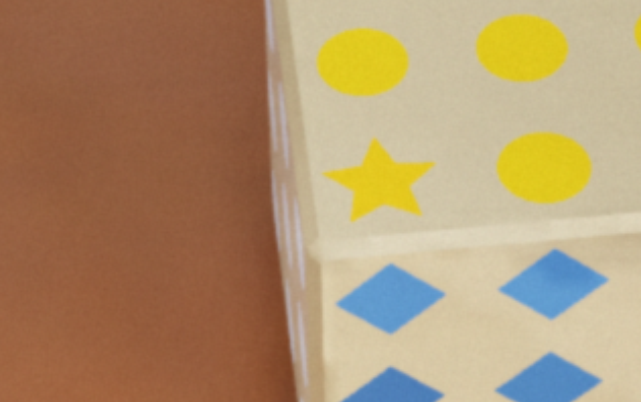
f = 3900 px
What distance separates the patterned beige block at column 524, row 236 from the camera? The patterned beige block at column 524, row 236 sits about 430 millimetres away.
Please determine how far apart the patterned beige block at column 524, row 236 and pixel column 289, row 171 are. roughly 34 millimetres
Range to pixel column 410, row 354? It's about 442 millimetres away.
the depth at pixel column 289, row 171? That's 451 millimetres.
Distance of pixel column 575, row 25 from the lens? I'd estimate 449 millimetres.
Let me know the depth of pixel column 483, row 281. The depth is 434 millimetres.
